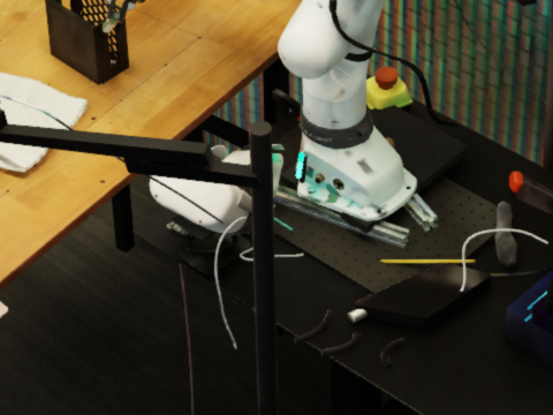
range to the black box @ (394,308): 3.33 metres
measured depth of the black container @ (77,38): 3.63 metres
the spot at pixel (351,40) distance to camera: 3.26 metres
direct distance the black box @ (394,308)–the black container @ (77,38): 0.80 metres
distance camera to the spot at pixel (308,231): 3.50 metres
the spot at pixel (536,402) depth estimate: 3.21 metres
farther of the spot at pixel (181,143) and the spot at pixel (430,180): The spot at pixel (430,180)
